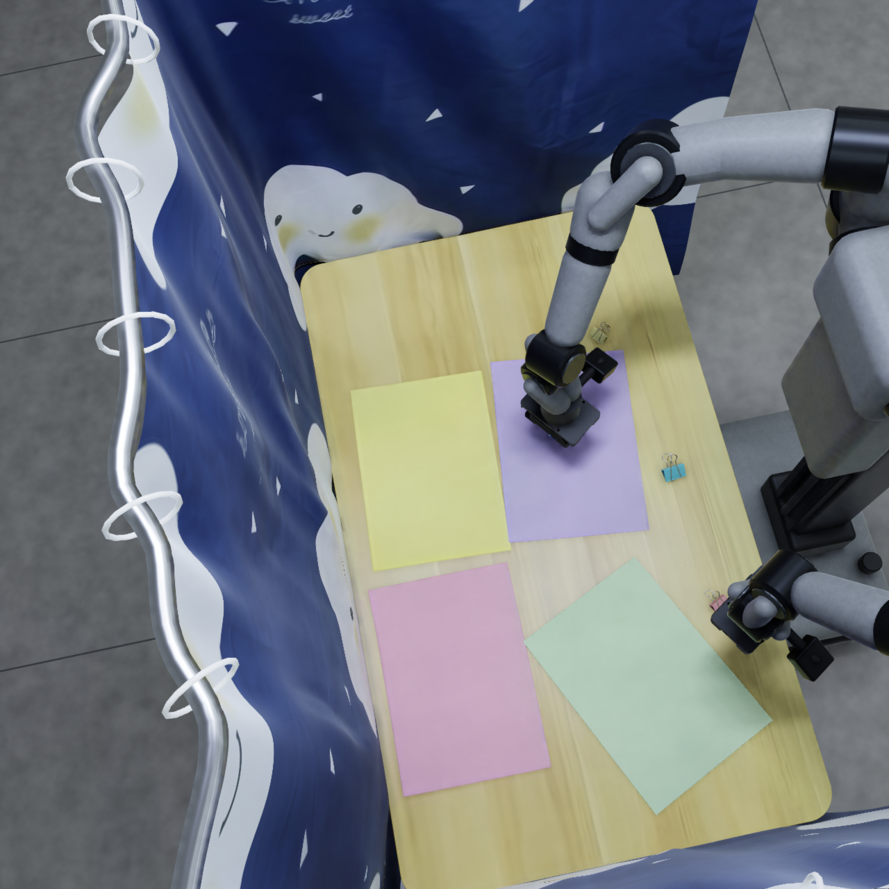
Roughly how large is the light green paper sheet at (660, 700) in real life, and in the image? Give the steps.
Physical size ≈ 29.6 cm
Endpoints: (579, 598), (714, 768)
Apparent size = √((714 − 579)² + (768 − 598)²) = 217 px
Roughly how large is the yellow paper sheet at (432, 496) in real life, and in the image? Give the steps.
Physical size ≈ 29.4 cm
Endpoints: (414, 380), (442, 560)
Apparent size = √((442 − 414)² + (560 − 380)²) = 182 px
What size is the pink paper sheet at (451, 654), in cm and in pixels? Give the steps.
Physical size ≈ 29.9 cm
Endpoints: (436, 575), (477, 782)
Apparent size = √((477 − 436)² + (782 − 575)²) = 211 px
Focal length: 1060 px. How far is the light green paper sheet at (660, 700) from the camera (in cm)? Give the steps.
Distance from the camera = focal length × physical size / apparent size = 1060 × 29.6 / 217 = 144.6 cm
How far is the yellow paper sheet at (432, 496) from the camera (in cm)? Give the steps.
Distance from the camera = focal length × physical size / apparent size = 1060 × 29.4 / 182 = 171.2 cm
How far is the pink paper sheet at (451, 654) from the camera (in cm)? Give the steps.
Distance from the camera = focal length × physical size / apparent size = 1060 × 29.9 / 211 = 150.2 cm
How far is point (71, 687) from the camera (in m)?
2.298
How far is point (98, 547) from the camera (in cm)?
239.9
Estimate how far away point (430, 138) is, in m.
1.480
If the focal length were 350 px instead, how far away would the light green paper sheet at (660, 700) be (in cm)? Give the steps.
Distance from the camera = focal length × physical size / apparent size = 350 × 29.6 / 217 = 47.7 cm
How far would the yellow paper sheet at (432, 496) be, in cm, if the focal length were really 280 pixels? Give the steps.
Distance from the camera = focal length × physical size / apparent size = 280 × 29.4 / 182 = 45.2 cm
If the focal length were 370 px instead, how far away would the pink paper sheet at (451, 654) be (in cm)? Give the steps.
Distance from the camera = focal length × physical size / apparent size = 370 × 29.9 / 211 = 52.4 cm
